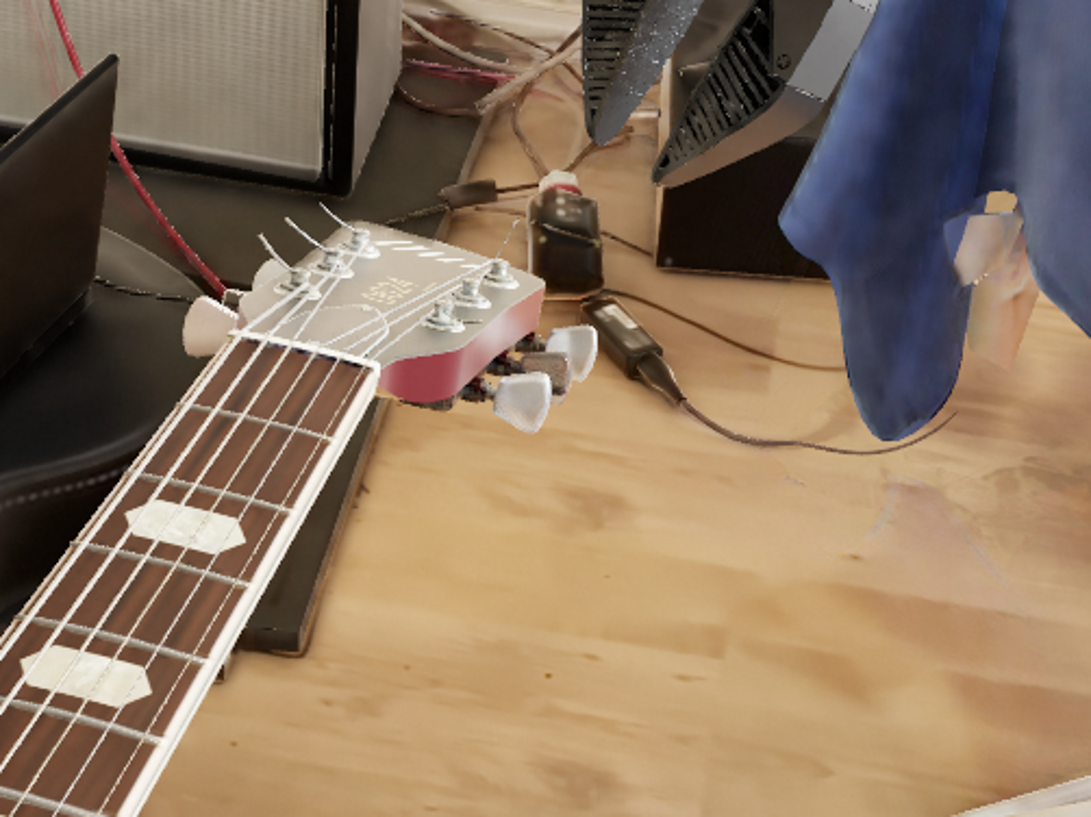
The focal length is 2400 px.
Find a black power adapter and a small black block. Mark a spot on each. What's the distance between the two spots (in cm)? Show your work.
Black power adapter: at (629, 340), depth ≈ 216.4 cm
Small black block: at (553, 216), depth ≈ 222.5 cm
Difference across the image ≈ 13.3 cm
Depth difference = 222.5 − 216.4 = 6.1 cm
Total distance = √(difference across the image² + depth difference²) = √(13.3² + 6.1²) = 14.6 cm
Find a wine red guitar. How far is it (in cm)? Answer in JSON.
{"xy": [114, 692], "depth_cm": 52.8}
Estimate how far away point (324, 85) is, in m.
2.262
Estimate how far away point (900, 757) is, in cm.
181.0
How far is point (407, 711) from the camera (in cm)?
180.8
